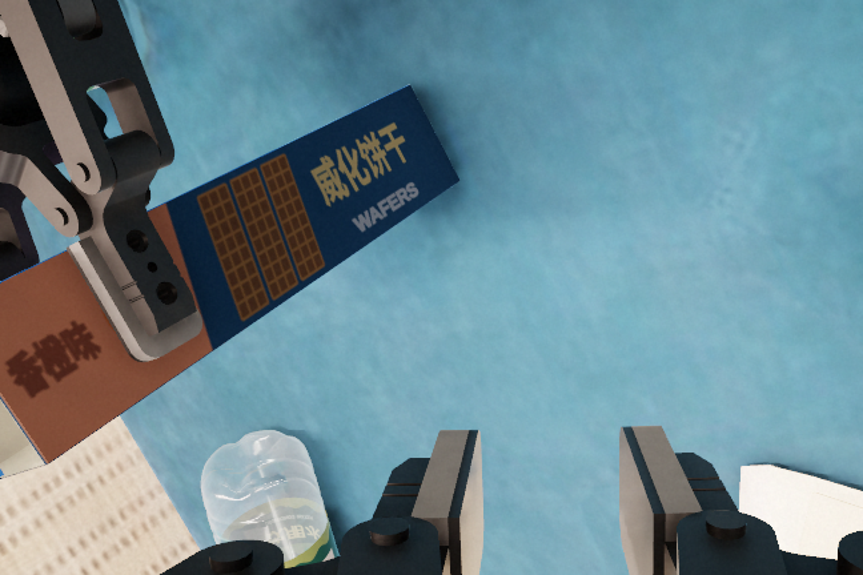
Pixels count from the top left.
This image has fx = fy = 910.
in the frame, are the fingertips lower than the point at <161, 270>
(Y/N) Y
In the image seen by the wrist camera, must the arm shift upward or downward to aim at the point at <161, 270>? up
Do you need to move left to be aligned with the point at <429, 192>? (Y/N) Y
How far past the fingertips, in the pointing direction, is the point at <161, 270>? 10.2 cm
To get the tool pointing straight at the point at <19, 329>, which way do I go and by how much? left: 13.3 cm; up: 0.9 cm
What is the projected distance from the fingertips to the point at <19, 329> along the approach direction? 7.9 cm
